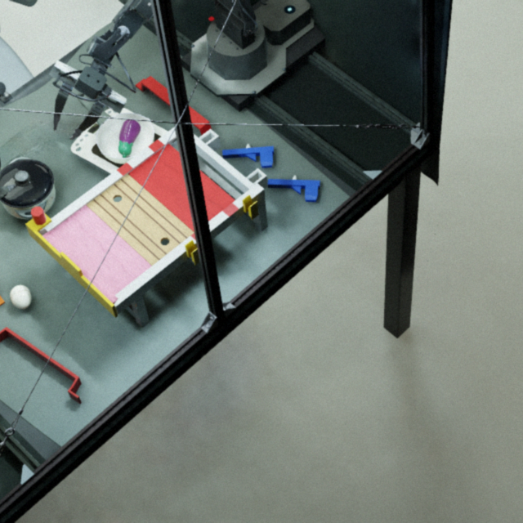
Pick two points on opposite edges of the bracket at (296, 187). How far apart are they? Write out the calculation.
Actual size: about 10.4 cm
Opposite edges: (268, 181), (317, 192)
Apparent size = sqrt((317 - 268)^2 + (192 - 181)^2) = 50 px
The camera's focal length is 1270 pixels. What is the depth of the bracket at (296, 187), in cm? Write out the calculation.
Depth = focal length * actual size / apparent size = 1270 * 10.4 / 50 = 264.2 cm
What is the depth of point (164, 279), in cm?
248.1
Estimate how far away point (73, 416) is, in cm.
232.6
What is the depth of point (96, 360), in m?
2.387
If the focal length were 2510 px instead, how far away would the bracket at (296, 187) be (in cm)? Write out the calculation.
Depth = focal length * actual size / apparent size = 2510 * 10.4 / 50 = 522.1 cm
